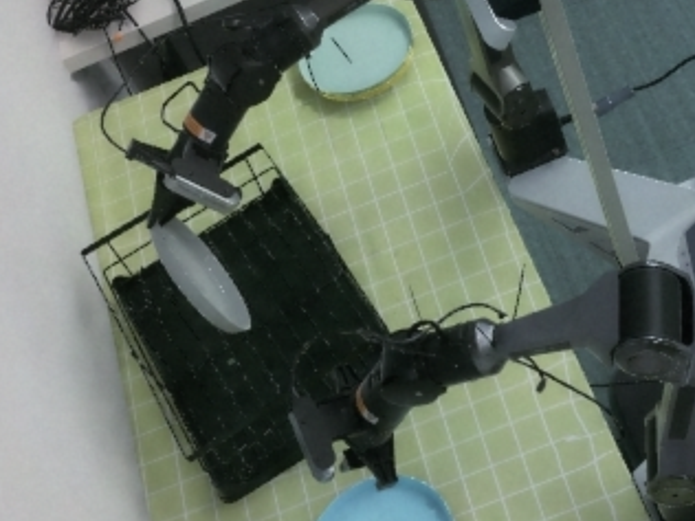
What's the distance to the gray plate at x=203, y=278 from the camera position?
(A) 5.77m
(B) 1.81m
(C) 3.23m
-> B
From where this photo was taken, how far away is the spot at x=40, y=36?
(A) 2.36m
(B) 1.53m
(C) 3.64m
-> A
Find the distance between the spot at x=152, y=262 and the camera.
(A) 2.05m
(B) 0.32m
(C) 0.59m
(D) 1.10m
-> A
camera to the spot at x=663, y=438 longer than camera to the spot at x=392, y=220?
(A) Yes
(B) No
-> B
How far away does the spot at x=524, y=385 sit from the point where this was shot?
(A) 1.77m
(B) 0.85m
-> A
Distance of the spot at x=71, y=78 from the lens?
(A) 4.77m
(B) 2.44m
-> B
